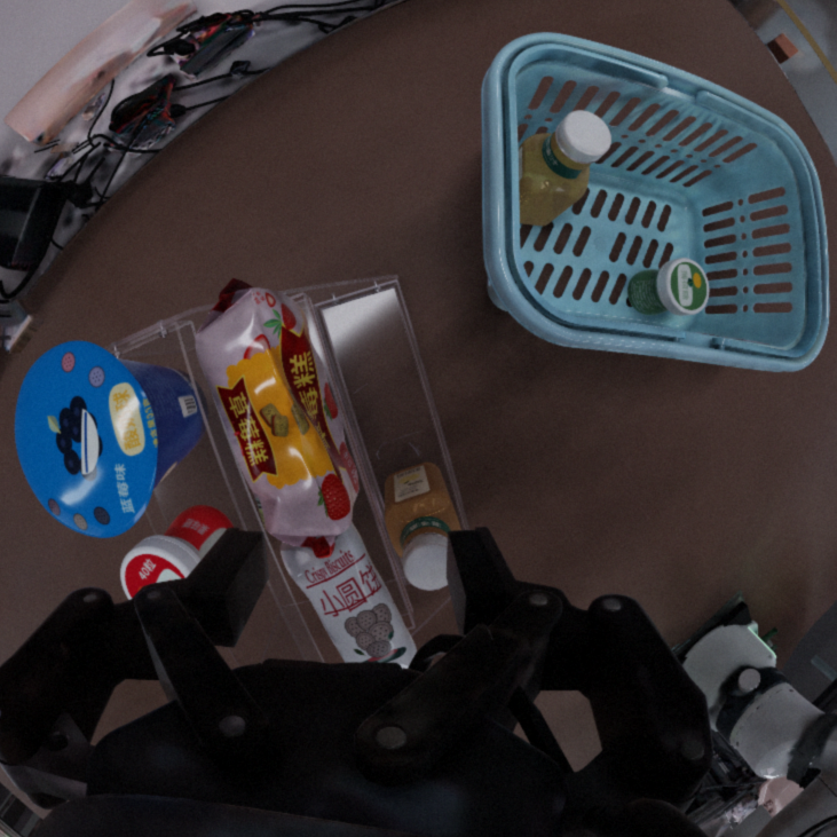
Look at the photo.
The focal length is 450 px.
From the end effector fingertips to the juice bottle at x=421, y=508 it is 0.180 metres.
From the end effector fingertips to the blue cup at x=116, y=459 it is 0.118 metres.
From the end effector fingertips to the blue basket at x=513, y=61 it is 0.324 metres.
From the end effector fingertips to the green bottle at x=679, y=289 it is 0.369 metres.
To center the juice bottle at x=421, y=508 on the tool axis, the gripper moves 0.037 metres right and 0.049 metres down.
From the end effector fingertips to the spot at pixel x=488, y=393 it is 0.306 metres.
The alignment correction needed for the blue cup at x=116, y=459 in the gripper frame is 0.114 metres left and 0.029 metres up.
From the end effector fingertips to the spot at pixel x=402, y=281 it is 0.318 metres.
